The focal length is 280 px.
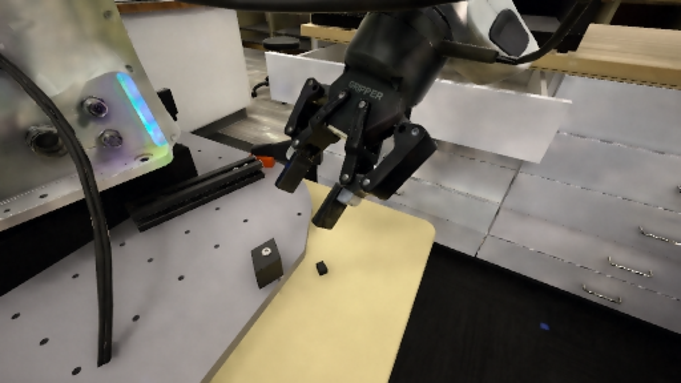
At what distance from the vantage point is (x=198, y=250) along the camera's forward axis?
276 mm

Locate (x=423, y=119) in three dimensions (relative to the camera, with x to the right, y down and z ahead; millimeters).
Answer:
(206, -180, 691)

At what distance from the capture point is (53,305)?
8.98 inches

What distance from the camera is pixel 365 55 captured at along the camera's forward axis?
19.8cm

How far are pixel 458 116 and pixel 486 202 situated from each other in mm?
452

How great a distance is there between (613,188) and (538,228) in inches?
9.23

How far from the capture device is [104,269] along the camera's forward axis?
0.196 m

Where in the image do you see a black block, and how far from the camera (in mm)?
[264,275], 238 mm

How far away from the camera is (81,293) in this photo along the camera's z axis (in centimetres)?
23.7

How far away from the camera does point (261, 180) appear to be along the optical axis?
1.222ft

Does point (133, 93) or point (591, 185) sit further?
point (591, 185)

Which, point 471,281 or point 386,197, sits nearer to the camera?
point 386,197

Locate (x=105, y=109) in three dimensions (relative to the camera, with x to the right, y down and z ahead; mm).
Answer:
(-203, -71, 241)

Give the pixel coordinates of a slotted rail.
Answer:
(238, 178)

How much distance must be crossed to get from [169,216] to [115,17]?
192 millimetres

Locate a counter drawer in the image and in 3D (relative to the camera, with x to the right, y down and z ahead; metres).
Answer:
(488, 177), at (0.491, -0.046, 0.924)

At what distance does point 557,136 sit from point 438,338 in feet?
2.449

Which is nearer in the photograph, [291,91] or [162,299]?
[162,299]

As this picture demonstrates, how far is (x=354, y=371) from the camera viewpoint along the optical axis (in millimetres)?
207

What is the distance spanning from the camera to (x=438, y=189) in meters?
1.035
